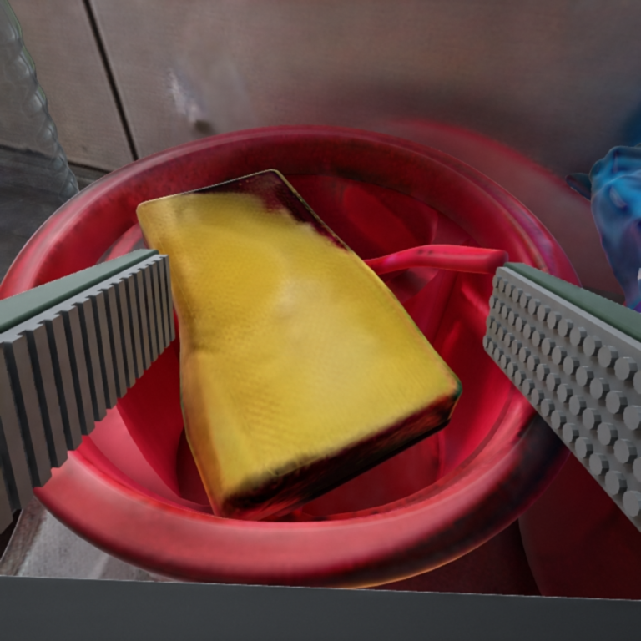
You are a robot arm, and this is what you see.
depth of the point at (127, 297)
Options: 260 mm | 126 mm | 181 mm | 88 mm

88 mm

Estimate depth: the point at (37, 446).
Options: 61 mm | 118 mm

61 mm

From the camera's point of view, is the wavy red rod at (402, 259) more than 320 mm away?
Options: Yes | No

No

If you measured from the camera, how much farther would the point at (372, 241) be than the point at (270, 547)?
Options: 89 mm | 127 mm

127 mm

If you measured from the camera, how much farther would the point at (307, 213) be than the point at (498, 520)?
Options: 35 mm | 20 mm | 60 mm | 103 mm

60 mm

